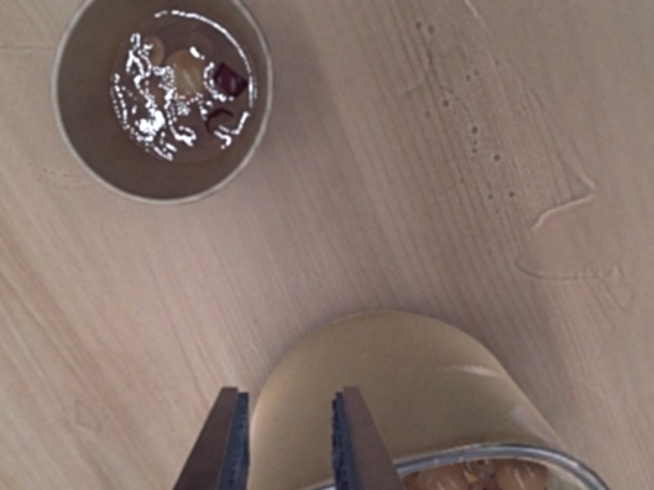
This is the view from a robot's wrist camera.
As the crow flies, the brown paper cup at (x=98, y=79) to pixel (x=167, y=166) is 4.0 cm.
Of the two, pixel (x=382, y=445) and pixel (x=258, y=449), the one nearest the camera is pixel (x=382, y=445).
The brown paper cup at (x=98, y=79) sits 23.3 cm from the camera.
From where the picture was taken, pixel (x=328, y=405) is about 24.3 cm away.
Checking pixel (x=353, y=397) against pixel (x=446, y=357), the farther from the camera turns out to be pixel (x=446, y=357).
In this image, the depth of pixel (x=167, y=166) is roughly 25.0 cm.
